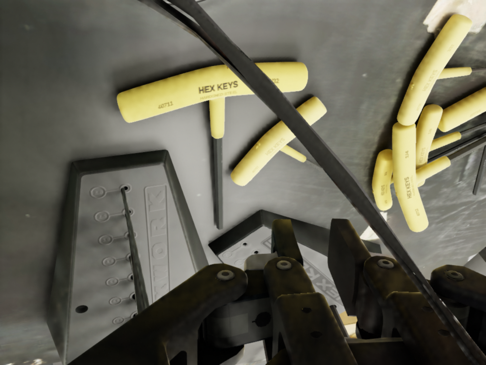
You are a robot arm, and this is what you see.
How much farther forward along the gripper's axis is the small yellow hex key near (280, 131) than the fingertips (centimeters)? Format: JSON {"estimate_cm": 10.5}
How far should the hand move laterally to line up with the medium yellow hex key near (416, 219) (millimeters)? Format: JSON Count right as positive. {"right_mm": 121}
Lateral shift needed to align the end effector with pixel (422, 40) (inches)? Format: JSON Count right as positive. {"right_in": 3.4}
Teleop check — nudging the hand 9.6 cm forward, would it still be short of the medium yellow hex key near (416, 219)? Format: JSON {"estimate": true}
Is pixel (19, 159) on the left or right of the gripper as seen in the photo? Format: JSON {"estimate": "left"}
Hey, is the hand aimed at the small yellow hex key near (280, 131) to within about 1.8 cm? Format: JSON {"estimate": false}
